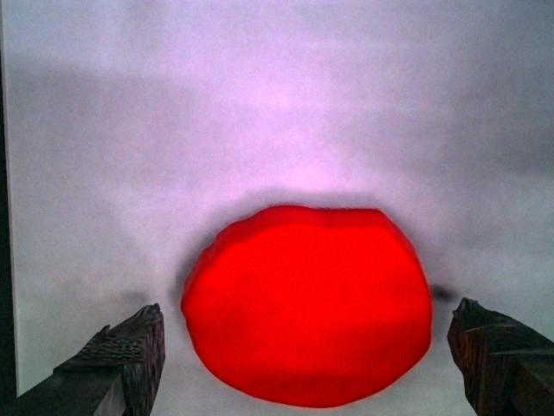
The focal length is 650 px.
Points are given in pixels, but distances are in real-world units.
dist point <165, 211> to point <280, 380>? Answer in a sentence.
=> Point <165, 211> and point <280, 380> are 5 centimeters apart.
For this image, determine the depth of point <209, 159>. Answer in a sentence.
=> From where the picture was taken, point <209, 159> is about 13 centimeters away.
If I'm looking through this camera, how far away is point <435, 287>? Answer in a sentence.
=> Judging by eye, point <435, 287> is 15 centimeters from the camera.
